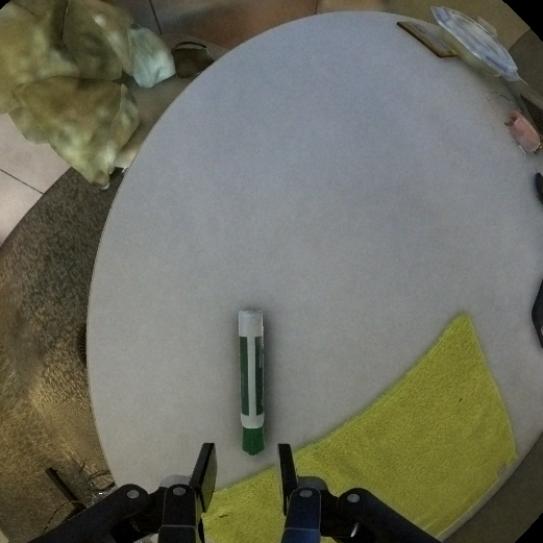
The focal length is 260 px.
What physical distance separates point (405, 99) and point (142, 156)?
0.31 metres

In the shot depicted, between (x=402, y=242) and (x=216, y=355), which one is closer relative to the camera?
(x=216, y=355)

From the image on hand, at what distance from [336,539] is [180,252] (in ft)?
0.70

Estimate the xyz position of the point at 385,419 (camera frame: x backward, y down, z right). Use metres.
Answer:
(-0.187, 0.131, 0.104)

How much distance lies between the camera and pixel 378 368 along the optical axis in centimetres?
19.7

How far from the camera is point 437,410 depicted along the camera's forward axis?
191 millimetres

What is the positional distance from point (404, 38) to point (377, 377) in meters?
0.51

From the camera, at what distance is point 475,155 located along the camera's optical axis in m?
0.23

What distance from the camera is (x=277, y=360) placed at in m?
0.19

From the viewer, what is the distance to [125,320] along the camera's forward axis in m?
0.19

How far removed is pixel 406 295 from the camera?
0.21m

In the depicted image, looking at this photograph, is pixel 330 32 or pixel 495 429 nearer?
pixel 495 429

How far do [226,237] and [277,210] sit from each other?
4.8 centimetres

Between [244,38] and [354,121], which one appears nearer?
[354,121]

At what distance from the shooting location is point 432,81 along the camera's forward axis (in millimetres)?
249

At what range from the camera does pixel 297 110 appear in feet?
0.73

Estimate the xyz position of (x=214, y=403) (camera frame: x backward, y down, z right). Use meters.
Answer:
(-0.186, 0.108, -0.046)
